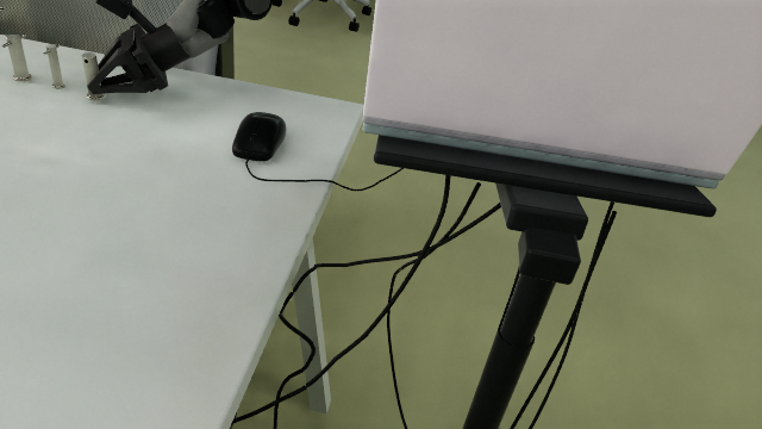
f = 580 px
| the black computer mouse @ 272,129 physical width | 6.0 cm |
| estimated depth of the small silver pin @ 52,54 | 84.1 cm |
